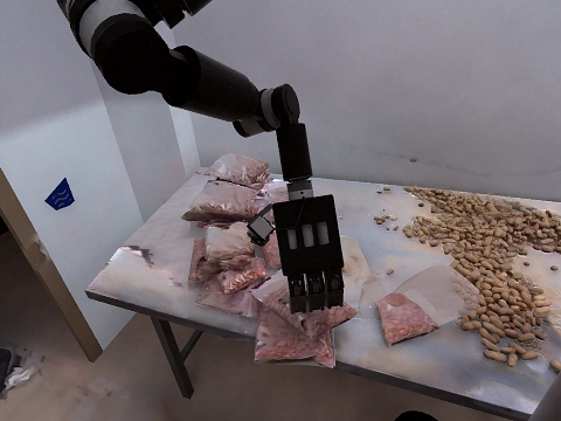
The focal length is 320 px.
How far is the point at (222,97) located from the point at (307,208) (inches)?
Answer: 8.7 in
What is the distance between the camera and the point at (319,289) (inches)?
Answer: 21.4 in
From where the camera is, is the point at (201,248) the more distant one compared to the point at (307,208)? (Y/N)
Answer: Y
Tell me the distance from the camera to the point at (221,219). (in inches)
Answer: 41.6 in
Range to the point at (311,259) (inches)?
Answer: 21.0 in
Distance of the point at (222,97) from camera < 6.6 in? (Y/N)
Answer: N
